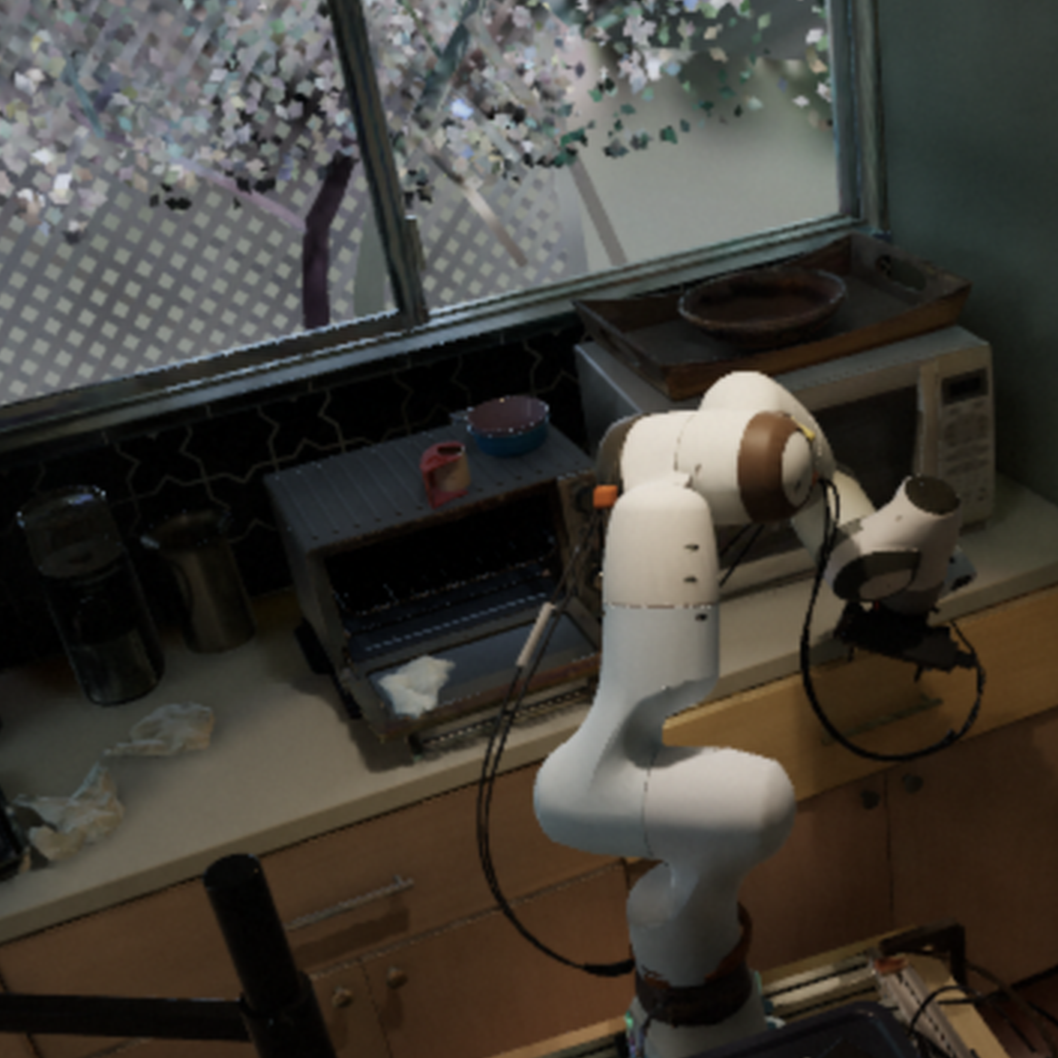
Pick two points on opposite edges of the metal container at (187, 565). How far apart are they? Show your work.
True size ≈ 21.3 cm
Edges: (175, 515), (210, 652)
Size in pixels = sqrt((210 - 175)^2 + (652 - 515)^2) = 141 px
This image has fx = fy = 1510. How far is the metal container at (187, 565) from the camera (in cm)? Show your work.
Distance = focal length * true size / size in pixels = 1510 * 21.3 / 141 = 228.1 cm
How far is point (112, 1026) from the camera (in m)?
1.061
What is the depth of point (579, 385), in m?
2.401
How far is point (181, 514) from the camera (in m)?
2.287
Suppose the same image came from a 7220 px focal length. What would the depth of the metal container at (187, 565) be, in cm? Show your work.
Distance = focal length * true size / size in pixels = 7220 * 21.3 / 141 = 1090.7 cm
